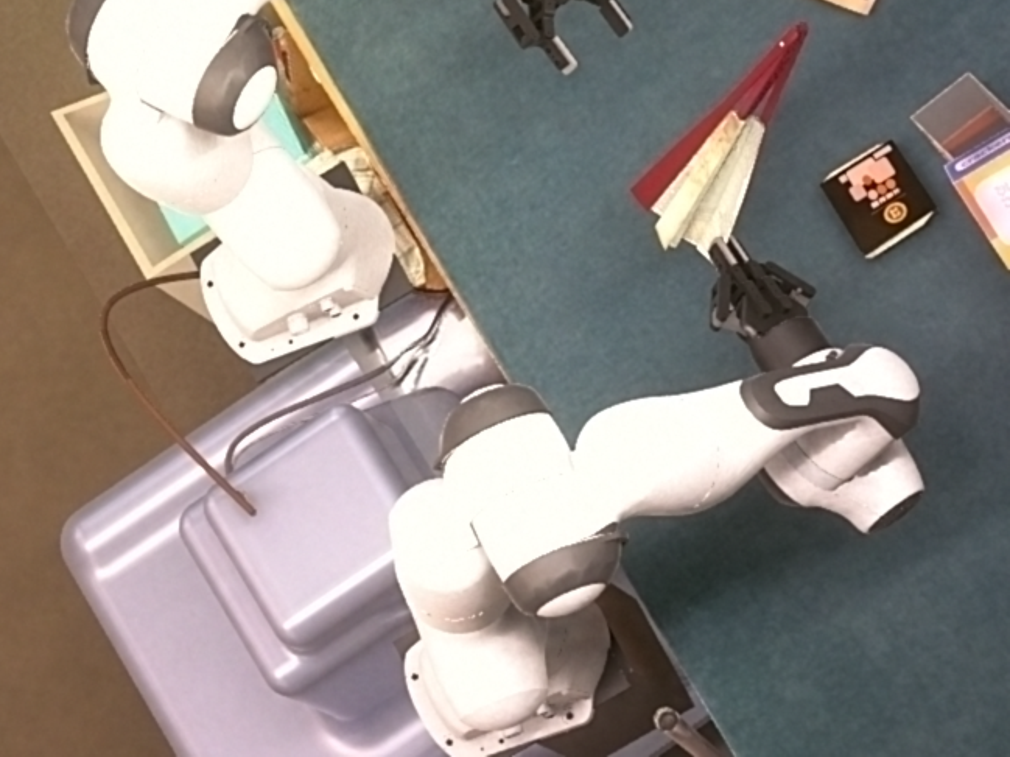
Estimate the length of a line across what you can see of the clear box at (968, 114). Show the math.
Actual size ≈ 7.8 cm
Endpoints: (932, 143), (992, 96)
Size in pixels = sqrt((992 - 932)^2 + (143 - 96)^2) = 76 px
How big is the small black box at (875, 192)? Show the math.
Actual size ≈ 9.7 cm
Endpoints: (854, 160), (903, 236)
Size in pixels = sqrt((903 - 854)^2 + (236 - 160)^2) = 90 px
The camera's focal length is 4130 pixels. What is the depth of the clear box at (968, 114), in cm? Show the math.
Depth = focal length * actual size / size in pixels = 4130 * 7.8 / 76 = 423.9 cm
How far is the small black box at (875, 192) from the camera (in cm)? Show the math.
Depth = focal length * actual size / size in pixels = 4130 * 9.7 / 90 = 445.1 cm
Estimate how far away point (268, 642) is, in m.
4.532
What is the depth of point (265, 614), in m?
4.477
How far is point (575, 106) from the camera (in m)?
4.522
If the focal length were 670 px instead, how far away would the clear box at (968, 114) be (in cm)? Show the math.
Depth = focal length * actual size / size in pixels = 670 * 7.8 / 76 = 68.8 cm
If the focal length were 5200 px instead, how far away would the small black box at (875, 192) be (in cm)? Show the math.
Depth = focal length * actual size / size in pixels = 5200 * 9.7 / 90 = 560.4 cm
